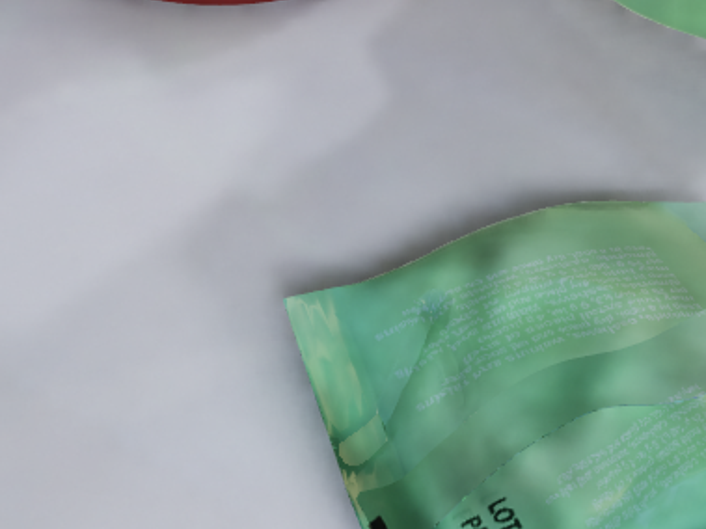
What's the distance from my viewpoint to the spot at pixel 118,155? approximately 42.8 cm
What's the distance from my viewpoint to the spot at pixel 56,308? approximately 40.2 cm
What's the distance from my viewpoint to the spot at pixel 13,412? approximately 38.5 cm
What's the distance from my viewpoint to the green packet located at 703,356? approximately 35.5 cm
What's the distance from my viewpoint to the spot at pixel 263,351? approximately 39.2 cm
